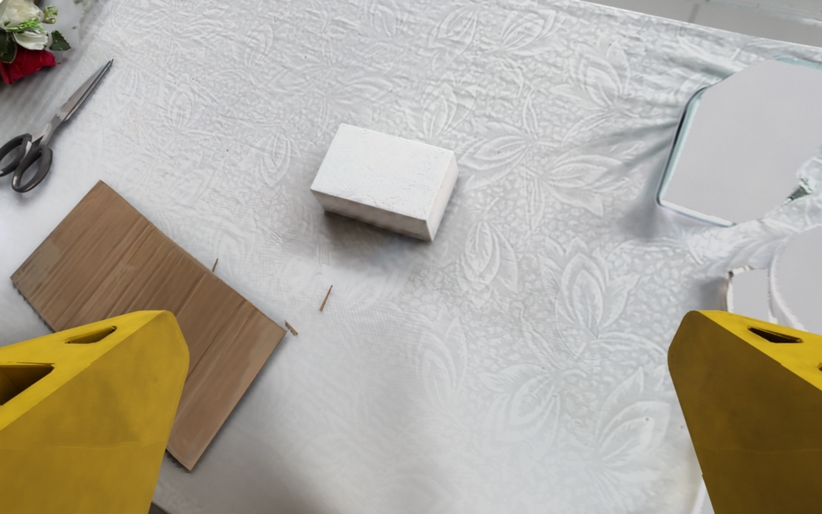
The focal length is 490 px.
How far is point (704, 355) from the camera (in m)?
0.084
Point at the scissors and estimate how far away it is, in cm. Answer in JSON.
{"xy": [69, 110], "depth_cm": 49.7}
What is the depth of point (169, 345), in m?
0.088
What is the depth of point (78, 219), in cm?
45.5
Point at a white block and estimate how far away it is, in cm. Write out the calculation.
Position in the image: (393, 166)
Edge pixels: (323, 161), (449, 199)
Apparent span = sqrt((449 - 323)^2 + (199 - 161)^2) = 132 px
Physical span: about 10.3 cm
Distance from the camera = focal length * physical span / apparent span = 490 * 10.3 / 132 = 38.2 cm
